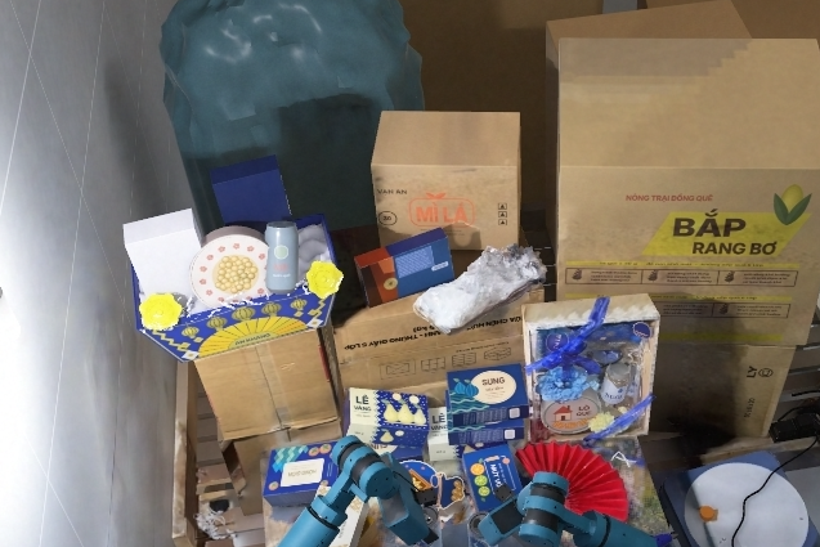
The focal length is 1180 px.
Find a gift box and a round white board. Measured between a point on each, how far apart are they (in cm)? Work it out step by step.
Gift box: pixel (612, 366), depth ~ 235.4 cm
Round white board: pixel (761, 534), depth ~ 239.7 cm
Offset in the image plane ~ 46.4 cm
Depth offset = 239.7 - 235.4 = 4.3 cm
Straight-line distance = sqrt(offset in the image plane**2 + depth offset**2) = sqrt(46.4**2 + 4.3**2) = 46.6 cm
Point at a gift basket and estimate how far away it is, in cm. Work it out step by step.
Location: (218, 301)
Edges: (132, 282), (328, 232)
Size in the image = sqrt((328 - 132)**2 + (282 - 232)**2) = 202 px
True size ~ 36.2 cm
Distance = focal length * true size / size in the image = 1180 * 36.2 / 202 = 211.5 cm
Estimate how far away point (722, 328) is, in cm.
240.8
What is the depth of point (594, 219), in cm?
220.3
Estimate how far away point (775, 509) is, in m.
2.44
